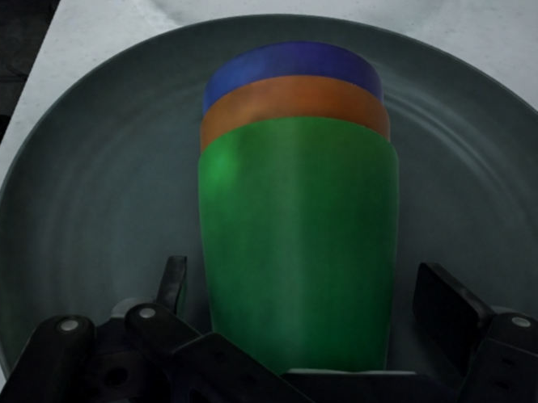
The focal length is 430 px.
Question: From the wrist camera view, how far is the spot at (340, 5) from the fingertips? Reply in plain English.
Answer: Around 23 centimeters, I'd say.

Question: Check the wrist cam and decide if the hand goes up or down to aim at the spot at (45, 191). Reply in plain English.
Answer: Needs to go up.

Question: How far is the spot at (412, 214) from the end of the gripper fingers? Reply in plain English.
Answer: The fingertips are 7 centimeters from the spot at (412, 214).

Question: how much left or right till im lined up with the spot at (45, 191)
Reply in plain English.
Answer: 11 centimeters to the left or so.

